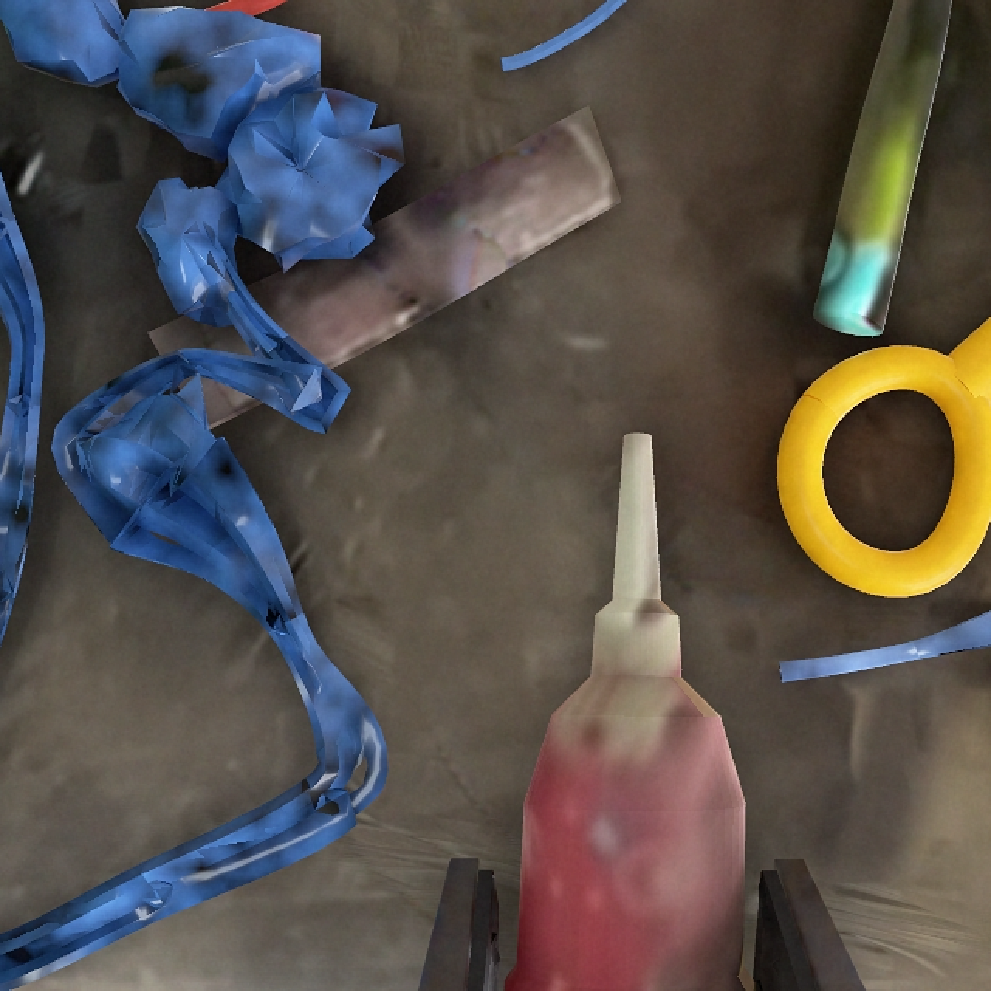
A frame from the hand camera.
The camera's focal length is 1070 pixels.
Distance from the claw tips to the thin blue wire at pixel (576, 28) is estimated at 5.7 in.
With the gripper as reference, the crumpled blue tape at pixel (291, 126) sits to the left.
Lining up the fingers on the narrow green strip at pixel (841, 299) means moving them 1.4 in right and 3.3 in up.
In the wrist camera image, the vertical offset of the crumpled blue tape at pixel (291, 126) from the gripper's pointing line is 4.3 in up.
